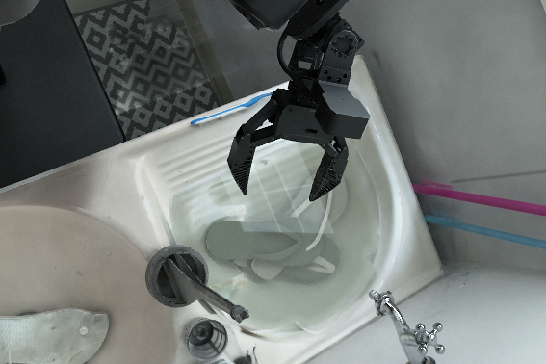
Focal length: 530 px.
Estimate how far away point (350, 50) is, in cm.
60.1
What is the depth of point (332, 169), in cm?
72.3
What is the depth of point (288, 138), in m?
0.664
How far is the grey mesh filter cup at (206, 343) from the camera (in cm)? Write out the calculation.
True size ≈ 6.9 cm
Opposite edges: (206, 317), (206, 361)
Size in pixels = 361 − 317 = 44 px
Depth = focal length × true size / size in pixels = 530 × 6.9 / 44 = 83.1 cm
